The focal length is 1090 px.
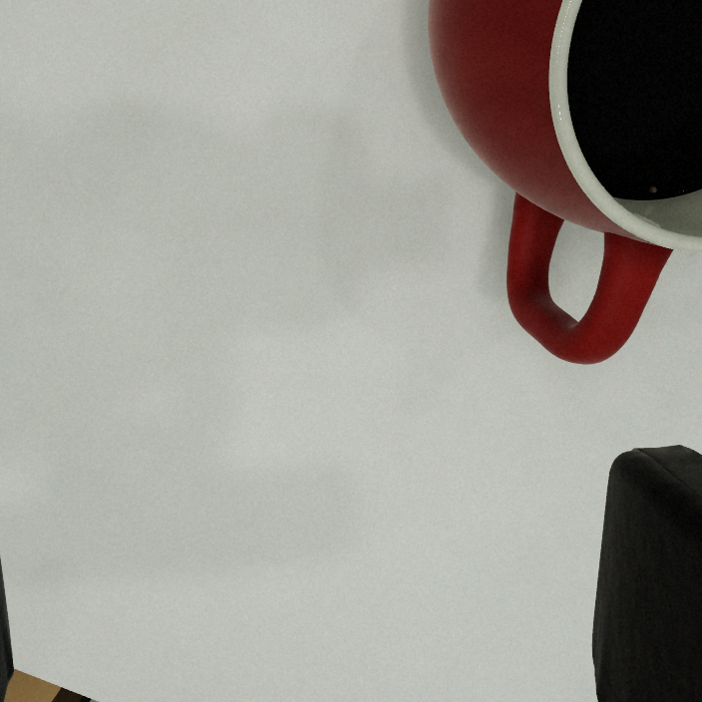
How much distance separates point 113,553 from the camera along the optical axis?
0.318 meters

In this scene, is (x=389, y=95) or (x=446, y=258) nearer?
(x=389, y=95)

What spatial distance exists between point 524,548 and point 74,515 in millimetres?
138

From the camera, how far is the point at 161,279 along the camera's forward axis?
0.287 meters

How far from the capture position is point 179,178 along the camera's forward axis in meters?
0.277

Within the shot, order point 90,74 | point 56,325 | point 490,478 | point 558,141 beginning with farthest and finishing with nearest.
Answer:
point 490,478
point 56,325
point 90,74
point 558,141

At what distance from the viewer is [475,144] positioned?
23.9 centimetres

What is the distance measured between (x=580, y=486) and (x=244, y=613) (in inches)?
4.33

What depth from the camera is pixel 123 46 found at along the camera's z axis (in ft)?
0.856

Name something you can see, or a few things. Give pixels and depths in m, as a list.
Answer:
- red cup (691, 60): 0.231 m

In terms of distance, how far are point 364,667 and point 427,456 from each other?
0.253 ft

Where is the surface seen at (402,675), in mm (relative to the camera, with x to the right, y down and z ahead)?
(16, 104, 356)

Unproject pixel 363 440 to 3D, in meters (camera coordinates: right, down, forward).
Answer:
(0.004, 0.026, 0.318)

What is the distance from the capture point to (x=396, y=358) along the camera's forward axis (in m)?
0.309

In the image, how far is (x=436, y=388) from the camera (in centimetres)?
31.6

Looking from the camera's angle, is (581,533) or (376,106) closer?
(376,106)

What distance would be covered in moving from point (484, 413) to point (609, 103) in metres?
0.116

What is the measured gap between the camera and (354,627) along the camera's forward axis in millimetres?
345
